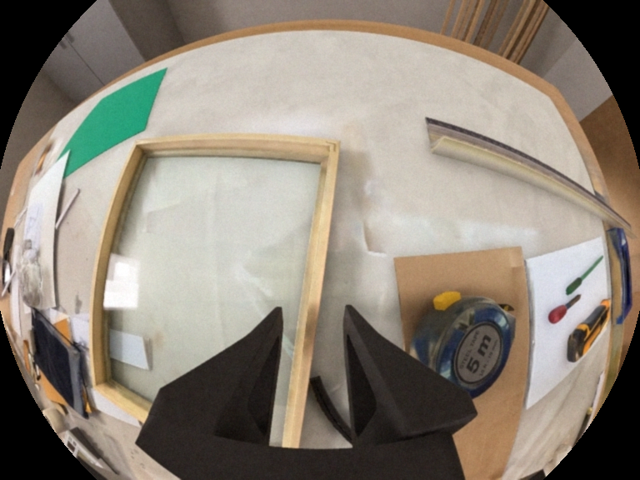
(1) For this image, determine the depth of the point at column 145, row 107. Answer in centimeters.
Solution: The depth is 17.5 cm.
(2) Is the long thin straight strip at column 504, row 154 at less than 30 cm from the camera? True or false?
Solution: true
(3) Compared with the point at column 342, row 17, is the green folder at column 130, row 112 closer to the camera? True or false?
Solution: true
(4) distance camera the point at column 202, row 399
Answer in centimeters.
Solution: It's about 3.8 cm away.
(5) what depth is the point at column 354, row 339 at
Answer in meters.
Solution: I'd estimate 0.081 m.
